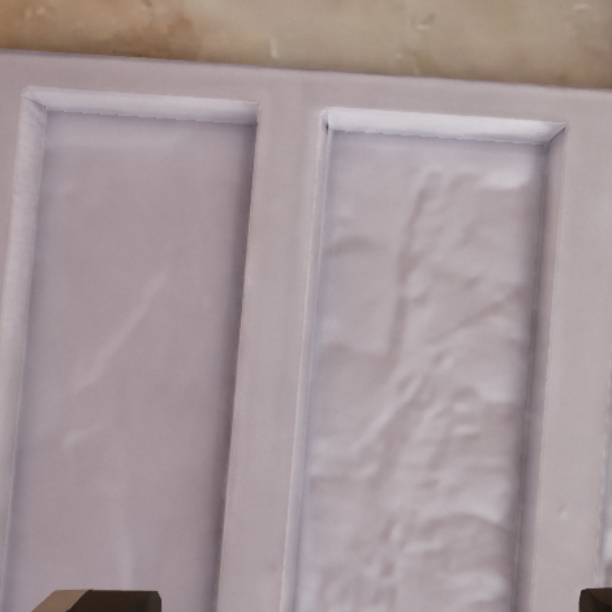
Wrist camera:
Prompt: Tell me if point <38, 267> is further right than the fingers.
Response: no

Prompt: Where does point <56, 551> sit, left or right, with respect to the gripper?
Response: left

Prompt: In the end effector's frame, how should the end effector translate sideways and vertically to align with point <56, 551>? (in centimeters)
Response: left 14.3 centimetres and down 6.3 centimetres

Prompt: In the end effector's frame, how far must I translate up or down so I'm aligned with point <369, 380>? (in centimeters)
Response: up 1.5 centimetres

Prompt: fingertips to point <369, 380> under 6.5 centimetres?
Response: no

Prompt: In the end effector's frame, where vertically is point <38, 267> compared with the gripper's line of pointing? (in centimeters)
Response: up 6.7 centimetres

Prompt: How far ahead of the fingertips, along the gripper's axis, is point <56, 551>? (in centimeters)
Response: 16.1 centimetres

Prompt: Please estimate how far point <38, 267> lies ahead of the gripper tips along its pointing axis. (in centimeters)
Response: 16.2 centimetres

